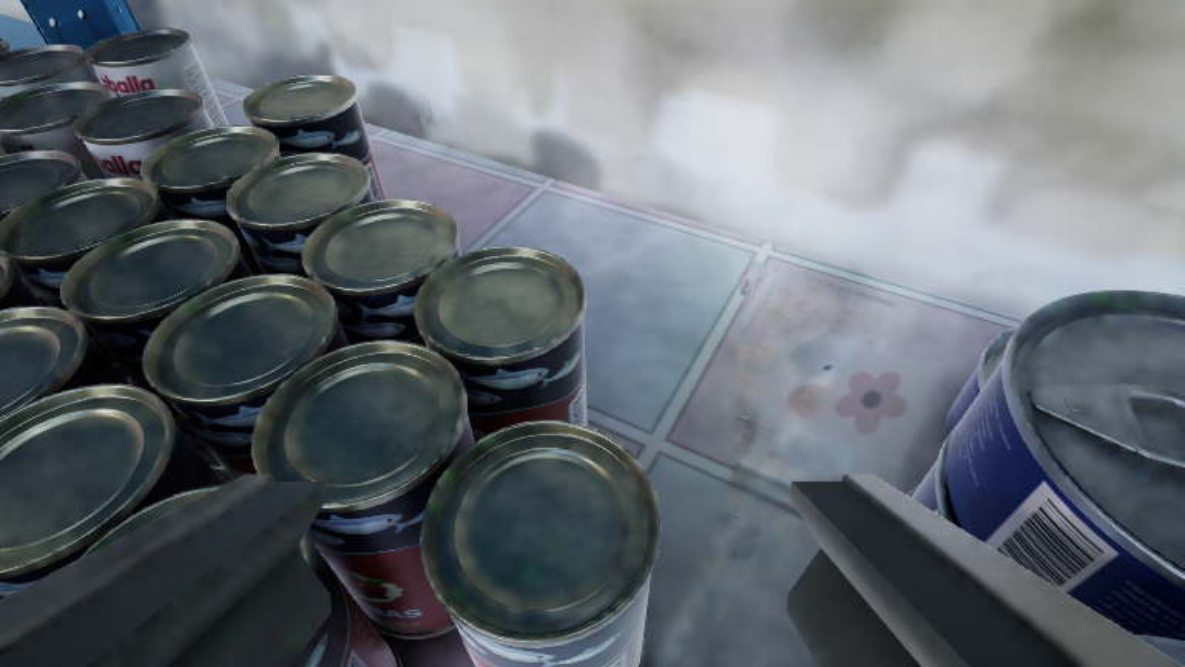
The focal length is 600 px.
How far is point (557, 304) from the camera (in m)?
0.195
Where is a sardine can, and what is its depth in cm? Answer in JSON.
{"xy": [551, 513], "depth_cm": 14.3}
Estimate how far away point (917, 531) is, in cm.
6.6
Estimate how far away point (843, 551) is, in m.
0.067
